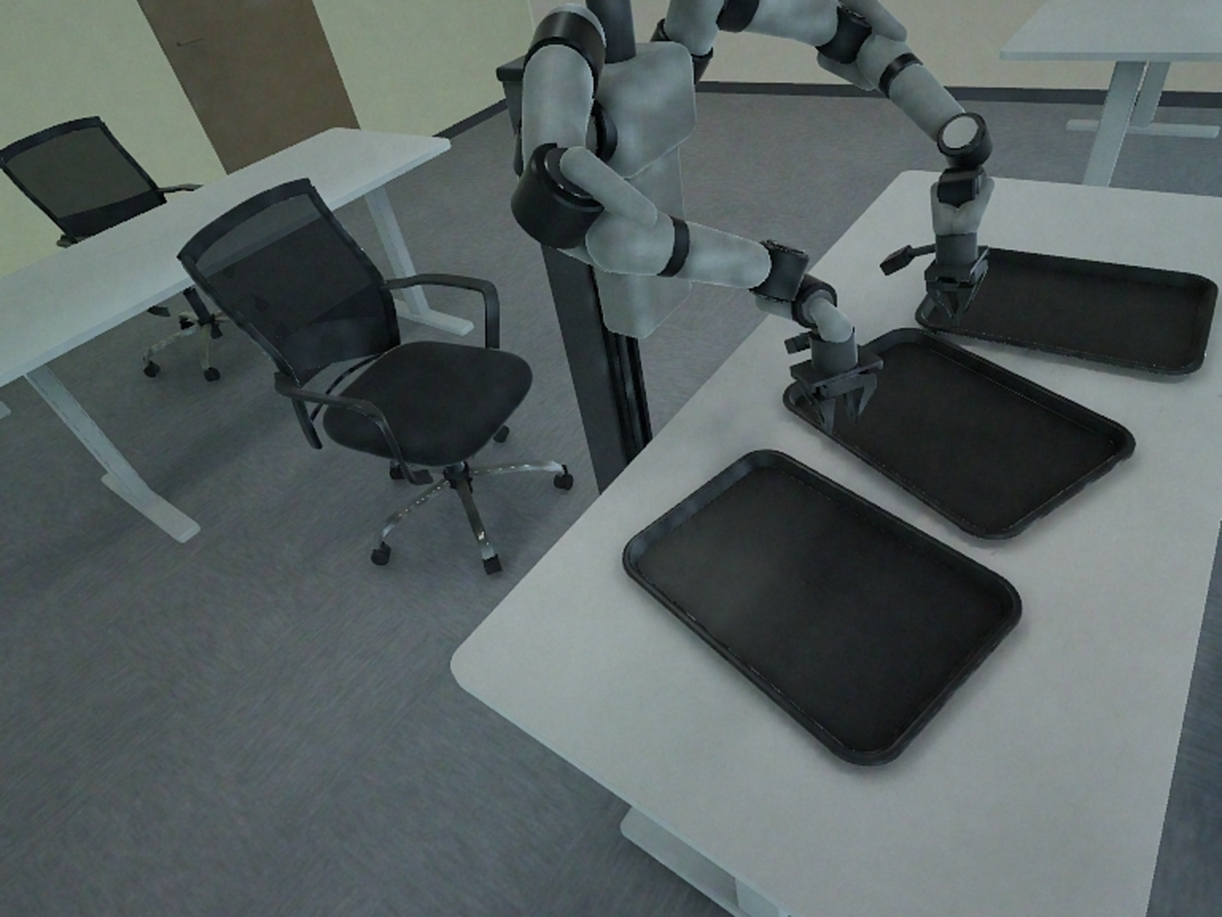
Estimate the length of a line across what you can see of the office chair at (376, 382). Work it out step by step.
Actual size ≈ 61.6 cm
Opposite edges: (302, 430), (499, 304)
Apparent size = √((499 - 302)² + (430 - 304)²) = 234 px
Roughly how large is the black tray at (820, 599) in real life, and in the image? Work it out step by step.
Actual size ≈ 41.4 cm
Opposite edges: (707, 482), (952, 695)
Apparent size = √((952 - 707)² + (695 - 482)²) = 325 px
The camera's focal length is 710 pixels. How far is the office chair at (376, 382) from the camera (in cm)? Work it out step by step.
Distance from the camera = focal length × actual size / apparent size = 710 × 61.6 / 234 = 186.9 cm
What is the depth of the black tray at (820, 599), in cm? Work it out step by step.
Distance from the camera = focal length × actual size / apparent size = 710 × 41.4 / 325 = 90.4 cm
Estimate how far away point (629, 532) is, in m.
1.004
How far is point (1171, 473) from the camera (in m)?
0.929
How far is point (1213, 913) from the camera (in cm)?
116.4
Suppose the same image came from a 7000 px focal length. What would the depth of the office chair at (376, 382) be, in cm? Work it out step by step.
Distance from the camera = focal length × actual size / apparent size = 7000 × 61.6 / 234 = 1842.7 cm
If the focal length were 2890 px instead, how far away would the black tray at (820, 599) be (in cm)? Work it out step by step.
Distance from the camera = focal length × actual size / apparent size = 2890 × 41.4 / 325 = 368.1 cm
